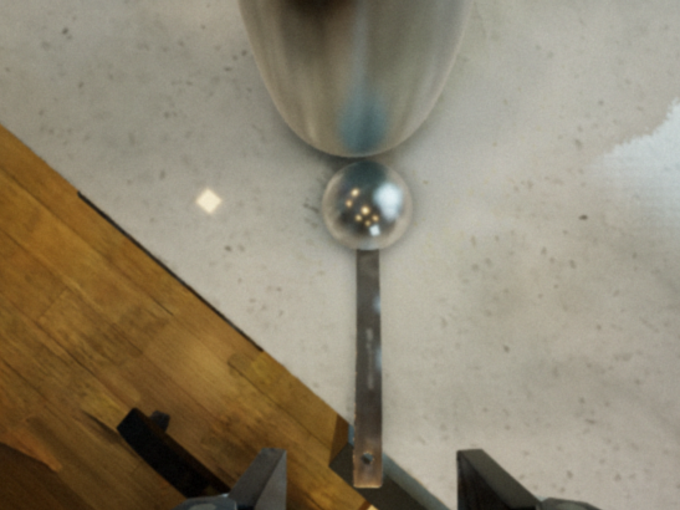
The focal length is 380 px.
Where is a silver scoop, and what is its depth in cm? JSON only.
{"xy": [372, 219], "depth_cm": 16.6}
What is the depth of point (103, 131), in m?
0.189
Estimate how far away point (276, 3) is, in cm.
10.4
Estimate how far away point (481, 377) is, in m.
0.177
